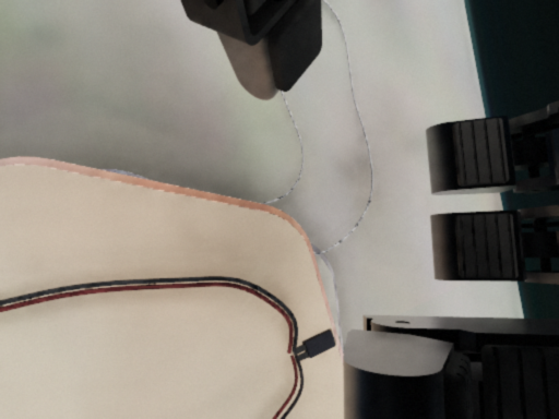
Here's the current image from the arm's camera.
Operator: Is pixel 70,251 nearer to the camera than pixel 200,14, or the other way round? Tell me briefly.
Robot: Going with pixel 200,14.
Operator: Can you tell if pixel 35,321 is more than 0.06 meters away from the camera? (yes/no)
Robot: yes
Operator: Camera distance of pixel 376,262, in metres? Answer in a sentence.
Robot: I'd say 0.228 meters.
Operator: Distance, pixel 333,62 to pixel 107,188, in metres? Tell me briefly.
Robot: About 0.143 meters, straight-line.
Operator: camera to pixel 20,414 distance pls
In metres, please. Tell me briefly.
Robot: Roughly 0.137 meters.
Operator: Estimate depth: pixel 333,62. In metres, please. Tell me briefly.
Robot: Somewhere near 0.209 meters.
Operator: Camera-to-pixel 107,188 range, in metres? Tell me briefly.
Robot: About 0.140 meters from the camera.
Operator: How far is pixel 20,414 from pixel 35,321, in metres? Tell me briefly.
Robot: About 0.037 meters, straight-line.
